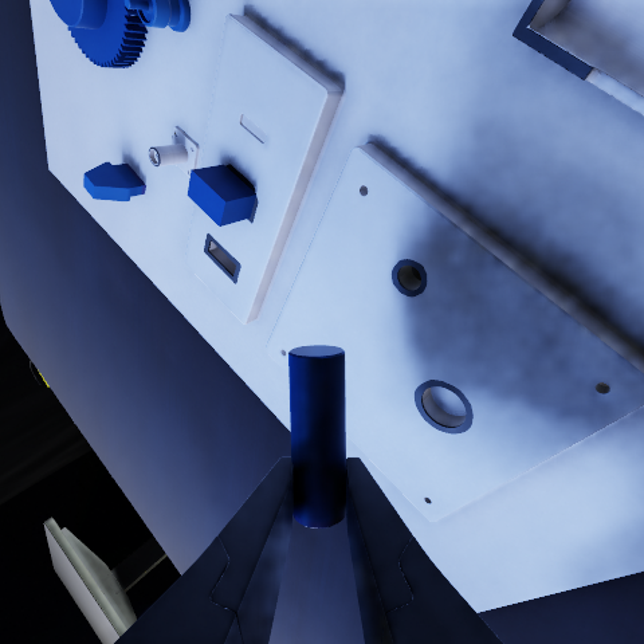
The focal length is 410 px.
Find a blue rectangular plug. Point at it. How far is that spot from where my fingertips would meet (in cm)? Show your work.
Where the fingertips would meet: at (324, 464), depth ≈ 12.4 cm
Blue rectangular plug: at (236, 201), depth ≈ 15.9 cm
Forward = object depth - fingertip depth = 15.9 - 12.4 = 3.5 cm
Right of the fingertips ≈ -3.4 cm
Down from the fingertips ≈ -8.9 cm
Straight-line distance = √(forward² + right² + down²) = √(3.5² + (-3.4)² + (-8.9)²) = 10.1 cm
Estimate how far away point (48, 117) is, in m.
0.267
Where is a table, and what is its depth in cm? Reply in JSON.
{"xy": [94, 595], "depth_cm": 131.5}
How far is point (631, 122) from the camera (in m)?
0.094
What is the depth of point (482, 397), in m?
0.137
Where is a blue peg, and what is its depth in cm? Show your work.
Pixel: (314, 454)
Edge pixels: (317, 345), (317, 528)
Apparent size = 528 - 345 = 183 px
True size ≈ 5.1 cm
Depth = focal length · true size / apparent size = 410 · 5.1 / 183 = 11.4 cm
